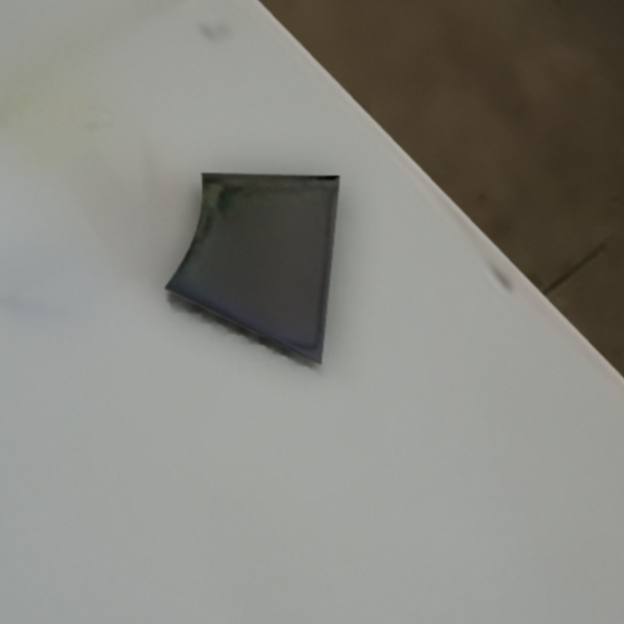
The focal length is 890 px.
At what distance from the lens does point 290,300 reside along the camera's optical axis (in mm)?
204

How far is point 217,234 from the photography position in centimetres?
19.9

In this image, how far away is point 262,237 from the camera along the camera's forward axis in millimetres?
204

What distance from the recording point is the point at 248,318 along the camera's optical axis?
7.98 inches

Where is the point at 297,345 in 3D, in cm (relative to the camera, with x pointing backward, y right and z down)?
(-20.3, -0.3, 0.8)

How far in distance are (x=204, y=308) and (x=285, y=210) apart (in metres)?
0.030

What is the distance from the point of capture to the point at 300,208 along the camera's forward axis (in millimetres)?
212

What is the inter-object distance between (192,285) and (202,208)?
0.017 metres

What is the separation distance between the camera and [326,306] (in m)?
0.208

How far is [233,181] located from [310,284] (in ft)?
0.099

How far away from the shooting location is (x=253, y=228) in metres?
0.203

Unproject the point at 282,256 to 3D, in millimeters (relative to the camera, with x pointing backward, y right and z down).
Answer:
(-205, -7, -13)

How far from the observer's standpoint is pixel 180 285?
0.662 ft
